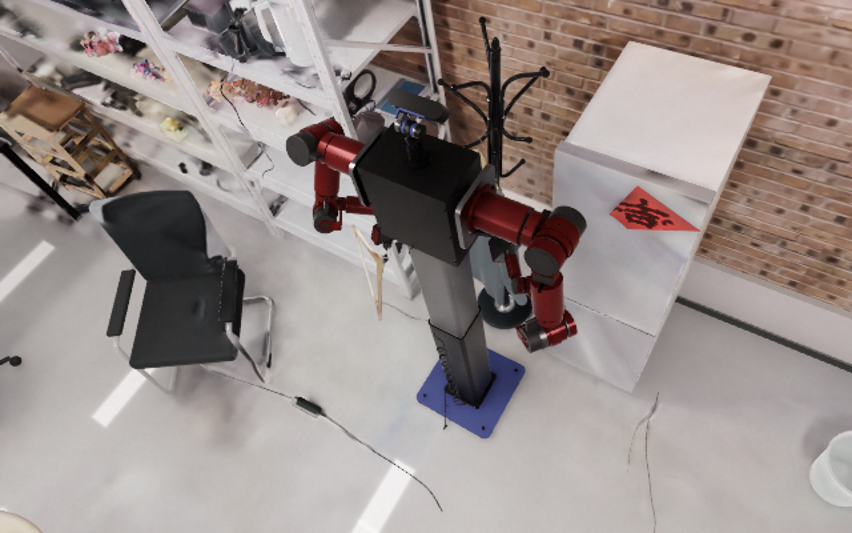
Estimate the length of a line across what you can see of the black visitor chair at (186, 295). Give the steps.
True size ≈ 81.6 cm
Edge pixels: (172, 190), (196, 364)
Size in pixels = sqrt((196 - 172)^2 + (364 - 190)^2) = 176 px
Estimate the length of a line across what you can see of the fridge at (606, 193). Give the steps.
True size ≈ 46.5 cm
Edge pixels: (554, 170), (702, 235)
Size in pixels = sqrt((702 - 554)^2 + (235 - 170)^2) = 162 px
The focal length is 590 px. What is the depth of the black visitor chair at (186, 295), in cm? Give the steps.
Distance from the camera = focal length * true size / size in pixels = 590 * 81.6 / 176 = 273.5 cm
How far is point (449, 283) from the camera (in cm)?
196.1
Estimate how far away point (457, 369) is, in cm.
263.7
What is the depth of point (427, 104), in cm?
144.9
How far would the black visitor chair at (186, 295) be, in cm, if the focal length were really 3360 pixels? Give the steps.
Distance from the camera = focal length * true size / size in pixels = 3360 * 81.6 / 176 = 1557.8 cm
